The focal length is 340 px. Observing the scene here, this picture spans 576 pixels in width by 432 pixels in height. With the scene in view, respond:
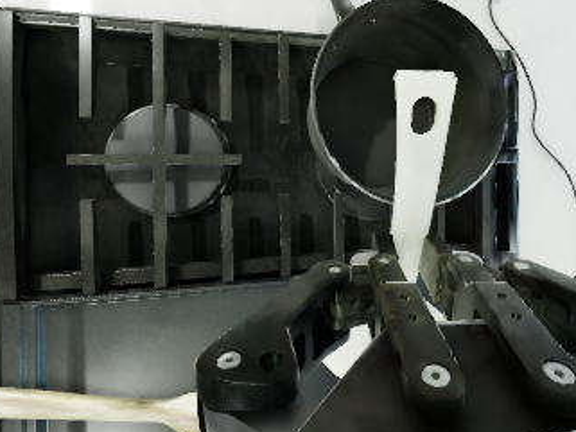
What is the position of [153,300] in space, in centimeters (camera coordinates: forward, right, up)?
(37.4, -12.1, -7.6)

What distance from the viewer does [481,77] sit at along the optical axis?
26.7 centimetres

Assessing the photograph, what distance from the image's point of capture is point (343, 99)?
352 millimetres

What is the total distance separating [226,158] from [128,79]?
0.147 m

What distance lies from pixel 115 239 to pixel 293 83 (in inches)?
10.24

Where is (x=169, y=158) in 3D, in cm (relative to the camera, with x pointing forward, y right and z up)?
(34.9, -10.6, 6.0)

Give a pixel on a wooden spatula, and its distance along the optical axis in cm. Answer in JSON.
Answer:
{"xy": [126, 409], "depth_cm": 37.6}

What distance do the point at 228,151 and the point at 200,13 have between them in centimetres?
15.0

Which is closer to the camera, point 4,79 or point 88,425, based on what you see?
point 4,79

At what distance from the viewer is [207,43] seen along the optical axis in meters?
0.365

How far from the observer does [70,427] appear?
1.267 feet

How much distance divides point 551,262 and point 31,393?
600mm

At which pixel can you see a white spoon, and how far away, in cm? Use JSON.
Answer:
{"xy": [408, 237], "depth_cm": 14.5}

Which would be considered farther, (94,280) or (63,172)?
(63,172)

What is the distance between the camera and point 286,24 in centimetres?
37.1

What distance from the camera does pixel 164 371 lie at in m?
0.383

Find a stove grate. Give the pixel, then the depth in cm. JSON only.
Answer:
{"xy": [4, 24], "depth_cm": 32.6}

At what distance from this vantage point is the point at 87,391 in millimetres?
381

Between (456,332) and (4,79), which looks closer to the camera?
(456,332)

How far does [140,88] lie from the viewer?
0.392 meters
